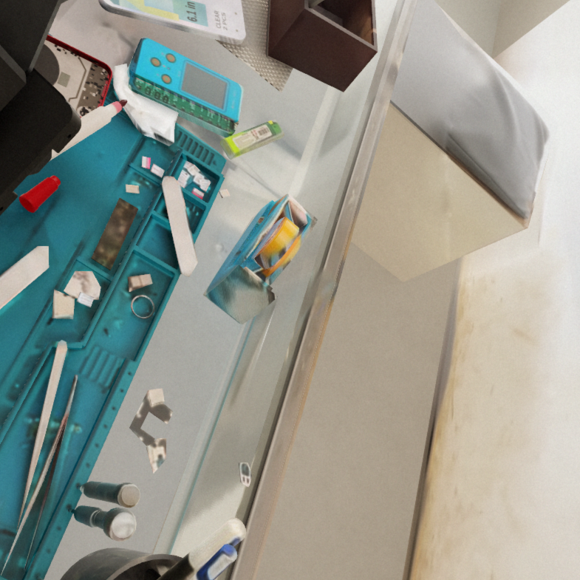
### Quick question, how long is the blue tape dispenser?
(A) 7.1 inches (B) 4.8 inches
(B)

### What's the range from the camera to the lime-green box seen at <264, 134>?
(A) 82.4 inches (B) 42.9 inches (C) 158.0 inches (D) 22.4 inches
(D)

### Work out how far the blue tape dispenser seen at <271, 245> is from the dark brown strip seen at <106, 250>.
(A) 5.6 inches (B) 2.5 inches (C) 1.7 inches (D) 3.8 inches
(A)

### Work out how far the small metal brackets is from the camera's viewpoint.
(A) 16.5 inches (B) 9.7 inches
(A)

